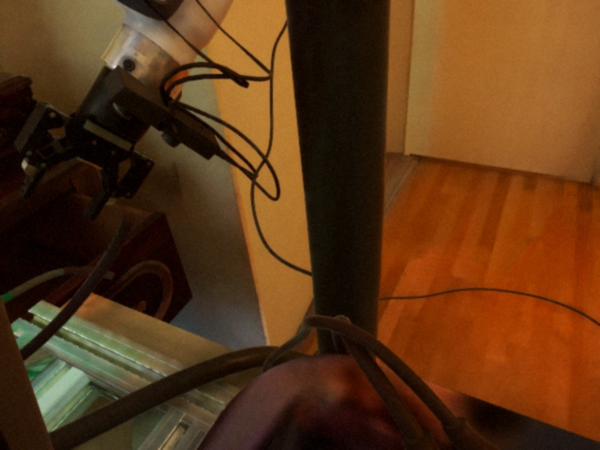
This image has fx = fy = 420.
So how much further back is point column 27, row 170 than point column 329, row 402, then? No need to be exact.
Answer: 13 inches.
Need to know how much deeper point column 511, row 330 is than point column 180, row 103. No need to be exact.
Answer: 37 inches.
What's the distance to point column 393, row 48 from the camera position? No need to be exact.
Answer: 81 inches.
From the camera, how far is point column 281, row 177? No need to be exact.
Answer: 43 inches.
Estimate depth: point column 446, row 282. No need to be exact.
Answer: 62 inches.
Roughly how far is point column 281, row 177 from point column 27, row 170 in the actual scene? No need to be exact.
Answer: 27 inches.
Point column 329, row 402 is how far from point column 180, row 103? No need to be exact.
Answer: 15 inches.
